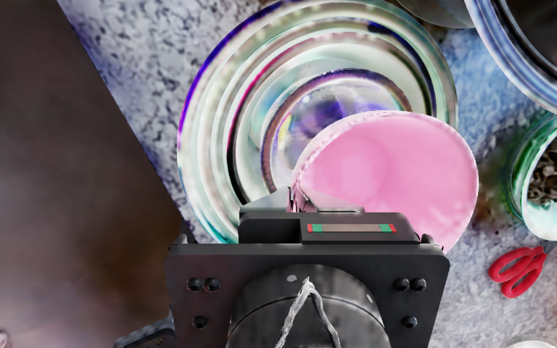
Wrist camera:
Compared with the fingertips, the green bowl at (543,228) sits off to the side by fourteen inches right.
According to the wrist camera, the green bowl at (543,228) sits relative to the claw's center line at six inches down.
